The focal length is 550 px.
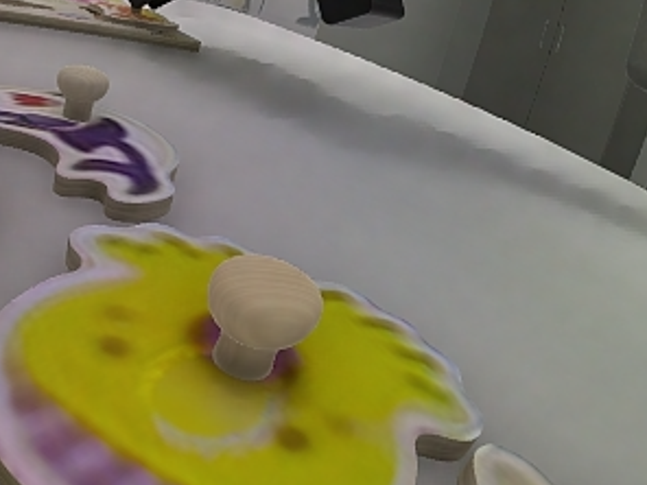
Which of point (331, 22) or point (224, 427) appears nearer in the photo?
point (224, 427)

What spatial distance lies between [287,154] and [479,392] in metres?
0.095

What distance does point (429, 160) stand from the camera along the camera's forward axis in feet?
0.672

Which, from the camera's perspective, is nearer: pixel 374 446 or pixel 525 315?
pixel 374 446

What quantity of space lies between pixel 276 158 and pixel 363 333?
8.1 cm

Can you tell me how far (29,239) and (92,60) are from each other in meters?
0.141

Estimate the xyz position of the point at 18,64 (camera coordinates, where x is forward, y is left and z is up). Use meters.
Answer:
(0.148, 0.097, 0.056)

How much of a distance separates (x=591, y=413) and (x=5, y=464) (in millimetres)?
80

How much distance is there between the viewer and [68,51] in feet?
0.612

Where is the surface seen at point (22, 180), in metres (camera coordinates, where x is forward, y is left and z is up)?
(0.084, 0.052, 0.010)

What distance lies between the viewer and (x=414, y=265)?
0.110 meters

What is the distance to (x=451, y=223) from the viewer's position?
0.142m

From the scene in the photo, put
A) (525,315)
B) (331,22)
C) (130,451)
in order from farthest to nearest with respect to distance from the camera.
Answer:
1. (331,22)
2. (525,315)
3. (130,451)

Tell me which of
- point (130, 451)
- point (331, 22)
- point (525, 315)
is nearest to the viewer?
point (130, 451)

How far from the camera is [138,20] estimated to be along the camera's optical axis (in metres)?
0.252

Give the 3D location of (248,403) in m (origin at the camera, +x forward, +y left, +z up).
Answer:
(0.054, 0.007, -0.016)

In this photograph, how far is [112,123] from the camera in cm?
11.5

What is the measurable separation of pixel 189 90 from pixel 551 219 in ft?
0.453

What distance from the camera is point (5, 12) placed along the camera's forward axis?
0.640 ft

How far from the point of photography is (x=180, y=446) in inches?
1.79

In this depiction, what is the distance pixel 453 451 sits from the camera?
2.36 inches

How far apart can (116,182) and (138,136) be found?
2.8cm
